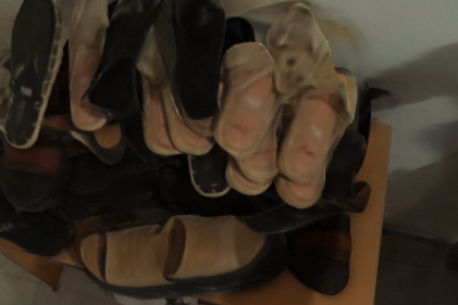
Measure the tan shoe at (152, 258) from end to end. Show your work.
Physical size ≈ 33.8 cm
Opposite edges: (82, 266), (284, 244)
Size in pixels = √((284 - 82)² + (266 - 244)²) = 203 px
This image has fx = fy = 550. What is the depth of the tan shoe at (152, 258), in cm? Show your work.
Depth = focal length × physical size / size in pixels = 550 × 33.8 / 203 = 91.6 cm
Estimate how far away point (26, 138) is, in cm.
84.3
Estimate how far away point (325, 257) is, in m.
0.91
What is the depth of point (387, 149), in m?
1.02
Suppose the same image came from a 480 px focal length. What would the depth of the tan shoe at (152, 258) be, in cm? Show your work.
Depth = focal length × physical size / size in pixels = 480 × 33.8 / 203 = 79.9 cm
